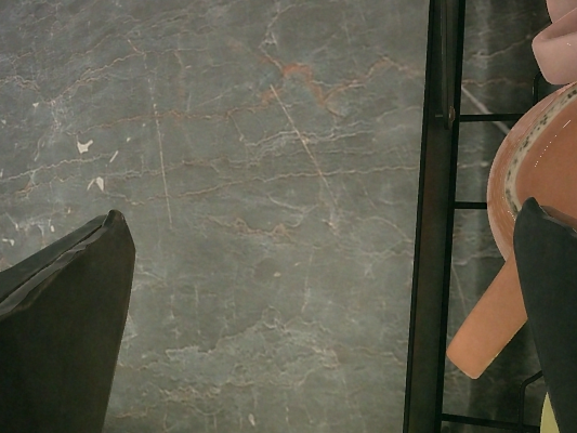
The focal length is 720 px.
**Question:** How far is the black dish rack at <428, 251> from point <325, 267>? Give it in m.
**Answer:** 0.09 m

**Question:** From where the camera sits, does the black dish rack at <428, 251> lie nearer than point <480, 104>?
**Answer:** Yes

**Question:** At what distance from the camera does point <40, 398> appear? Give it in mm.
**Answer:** 105 mm

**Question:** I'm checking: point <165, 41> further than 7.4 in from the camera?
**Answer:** Yes

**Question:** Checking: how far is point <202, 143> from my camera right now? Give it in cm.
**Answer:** 39 cm

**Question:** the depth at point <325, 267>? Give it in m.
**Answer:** 0.36 m

